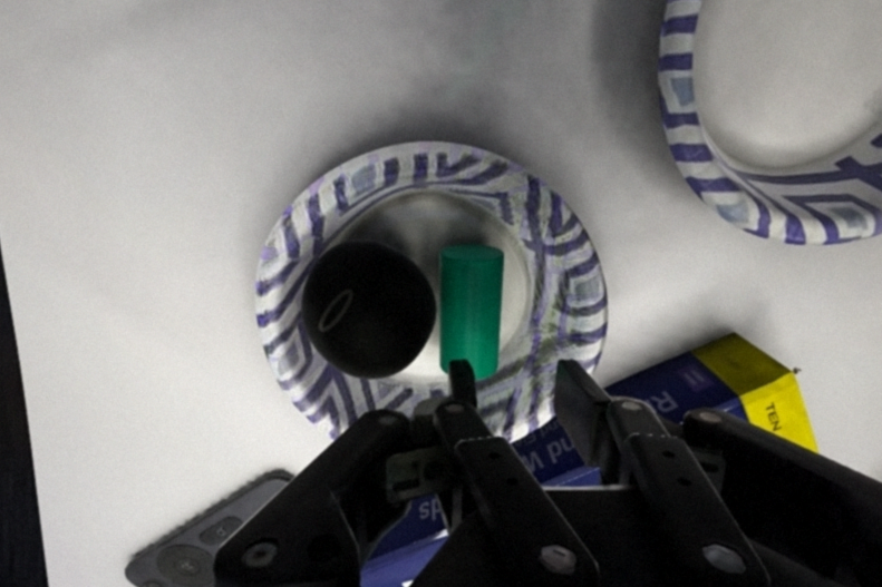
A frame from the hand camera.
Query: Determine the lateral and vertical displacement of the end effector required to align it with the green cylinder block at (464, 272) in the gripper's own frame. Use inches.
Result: Adjust 0.6 inches to the left and 1.4 inches up.
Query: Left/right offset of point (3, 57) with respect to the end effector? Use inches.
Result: 8.1 inches to the left, roughly.
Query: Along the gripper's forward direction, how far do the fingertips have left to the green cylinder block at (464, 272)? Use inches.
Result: Looks like 1.3 inches.
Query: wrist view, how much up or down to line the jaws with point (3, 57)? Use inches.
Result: It's 4.8 inches up.
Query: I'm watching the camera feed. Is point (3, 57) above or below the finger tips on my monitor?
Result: In the picture, point (3, 57) is above the finger tips.
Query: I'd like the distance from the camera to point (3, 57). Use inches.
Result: Its depth is about 7.4 inches.
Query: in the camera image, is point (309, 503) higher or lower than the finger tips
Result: Point (309, 503) is lower in the camera image.
